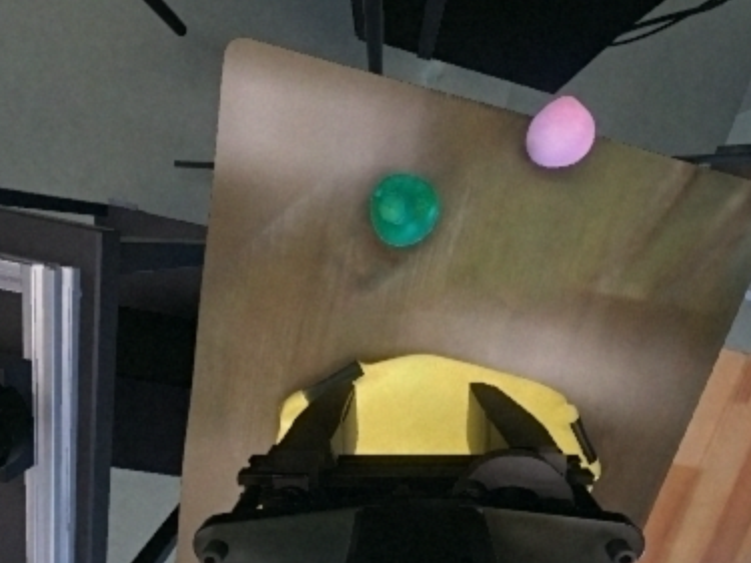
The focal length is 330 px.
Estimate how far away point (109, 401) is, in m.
0.28
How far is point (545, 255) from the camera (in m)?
0.26
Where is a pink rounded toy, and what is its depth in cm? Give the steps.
Pixel: (555, 135)
Edges: (538, 113), (582, 157)
Span in the image = √((582 − 538)² + (157 − 113)²) = 62 px
Real span ≈ 4.1 cm
Depth = focal length × real span / span in the image = 330 × 4.1 / 62 = 21.8 cm
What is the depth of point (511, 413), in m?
0.10
